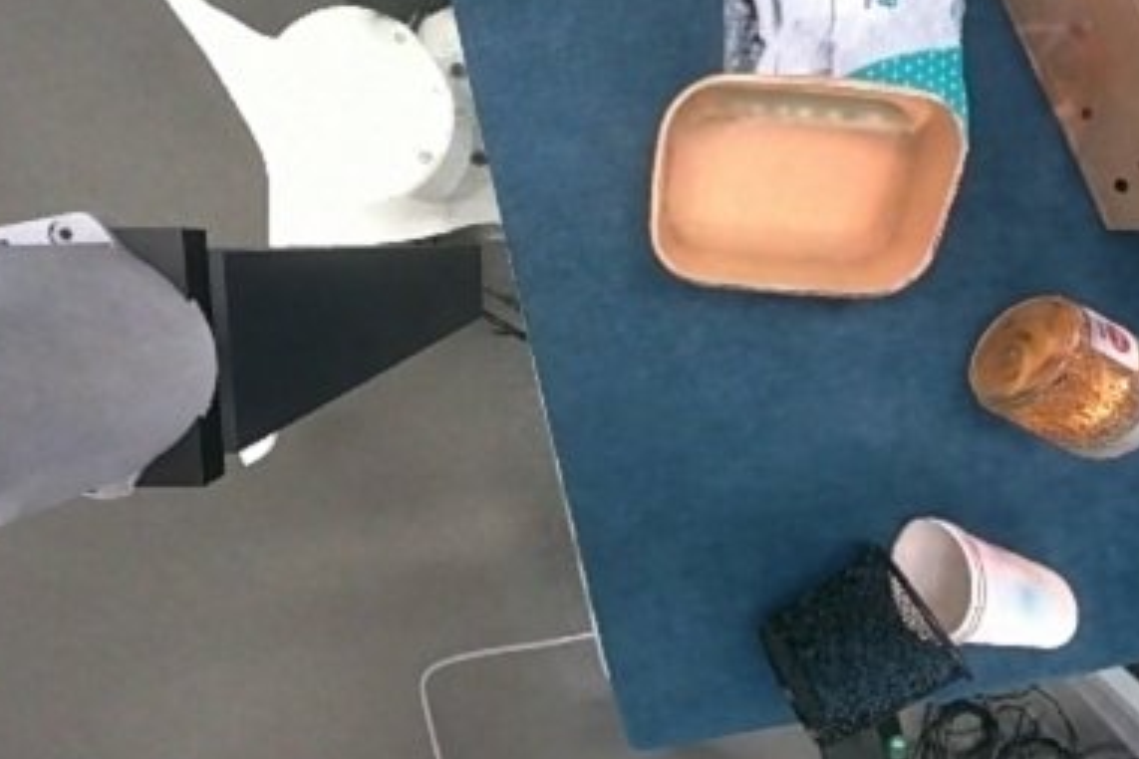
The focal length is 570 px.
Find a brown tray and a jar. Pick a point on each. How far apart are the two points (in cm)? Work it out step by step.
Brown tray: at (844, 150), depth ≈ 34.0 cm
Jar: at (1080, 360), depth ≈ 31.2 cm
Gap across the image ≈ 17.1 cm
Depth gap = 34.0 - 31.2 = 2.8 cm
Total distance = √(gap across the image² + depth gap²) = √(17.1² + 2.8²) = 17.3 cm
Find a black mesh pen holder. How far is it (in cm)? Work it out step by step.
Position in the image: (775, 658)
Edge pixels: (787, 701), (929, 607)
Span in pixels = √((929 - 787)² + (701 - 607)²) = 170 px
Real span ≈ 10.2 cm
Depth = focal length · real span / span in pixels = 570 · 10.2 / 170 = 34.2 cm
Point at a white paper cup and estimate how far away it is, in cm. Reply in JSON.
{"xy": [1026, 590], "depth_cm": 35.4}
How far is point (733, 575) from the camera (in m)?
0.409
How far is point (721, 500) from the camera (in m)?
0.402
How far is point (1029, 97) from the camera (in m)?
0.373
